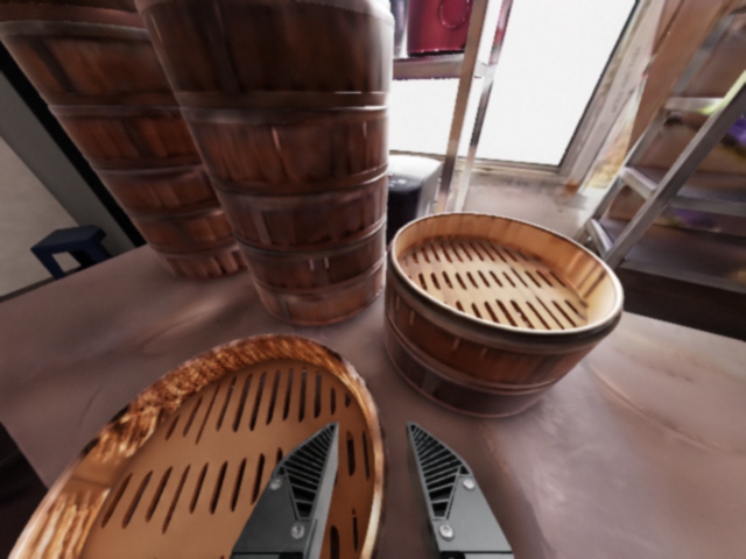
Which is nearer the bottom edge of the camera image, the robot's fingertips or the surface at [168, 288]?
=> The robot's fingertips are closer to the bottom edge than the surface at [168, 288].
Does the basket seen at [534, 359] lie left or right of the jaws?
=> Right!
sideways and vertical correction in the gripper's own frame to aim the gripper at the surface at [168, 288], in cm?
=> Go 35.5cm to the left and 9.3cm up.
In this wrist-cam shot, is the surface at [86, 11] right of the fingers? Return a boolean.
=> false
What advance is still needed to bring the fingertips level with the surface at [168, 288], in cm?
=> 24.0cm from the fingertips.
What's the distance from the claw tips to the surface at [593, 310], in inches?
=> About 8.6in.
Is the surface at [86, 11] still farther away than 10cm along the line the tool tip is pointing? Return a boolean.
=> false
